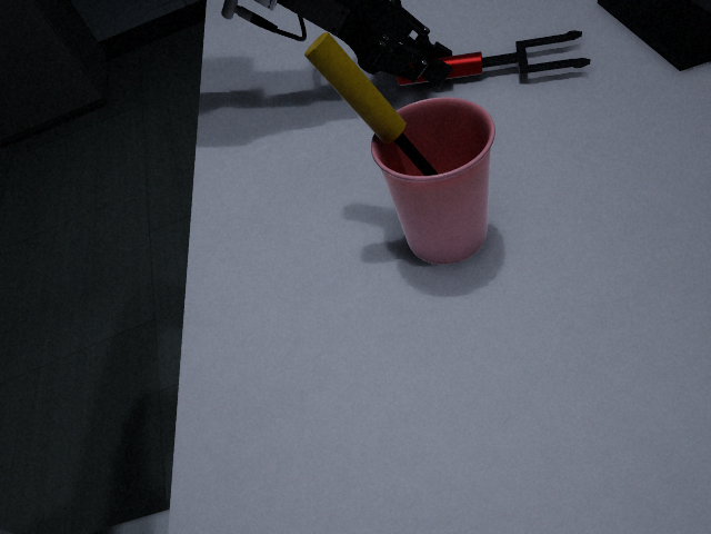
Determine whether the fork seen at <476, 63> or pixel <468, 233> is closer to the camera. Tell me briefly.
pixel <468, 233>

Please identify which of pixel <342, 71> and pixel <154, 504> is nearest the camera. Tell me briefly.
Should be pixel <342, 71>.

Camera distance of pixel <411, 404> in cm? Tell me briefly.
27.4 cm or so.

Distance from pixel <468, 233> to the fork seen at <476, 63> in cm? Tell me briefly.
My estimate is 19.5 cm.

